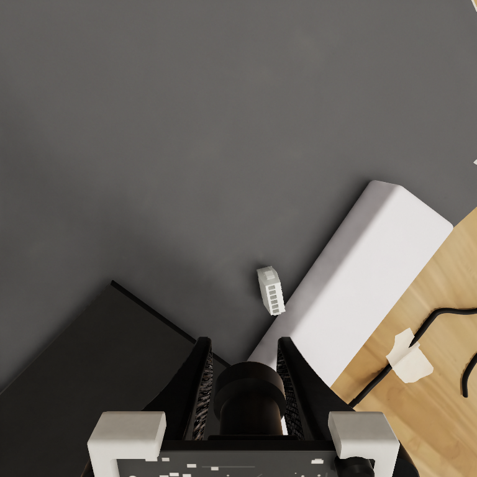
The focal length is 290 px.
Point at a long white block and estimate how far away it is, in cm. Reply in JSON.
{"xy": [351, 307], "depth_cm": 18.8}
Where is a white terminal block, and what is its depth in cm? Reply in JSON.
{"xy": [268, 274], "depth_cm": 18.4}
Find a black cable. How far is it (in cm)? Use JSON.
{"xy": [446, 310], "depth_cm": 24.1}
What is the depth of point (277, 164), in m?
0.18
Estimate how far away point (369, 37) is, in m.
0.17
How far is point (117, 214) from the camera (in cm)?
17.3
